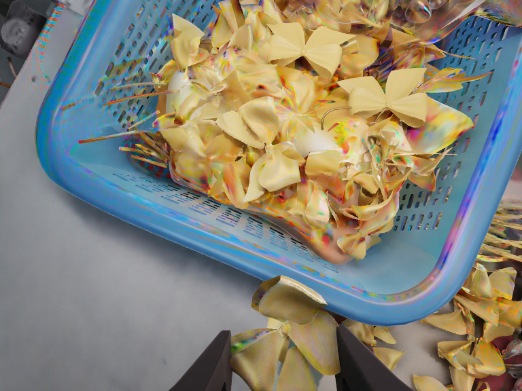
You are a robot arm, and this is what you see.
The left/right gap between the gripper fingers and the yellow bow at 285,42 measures 2 millimeters right.
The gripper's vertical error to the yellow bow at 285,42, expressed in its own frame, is 96 millimeters up.
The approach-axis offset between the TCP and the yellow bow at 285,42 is 101 millimeters.
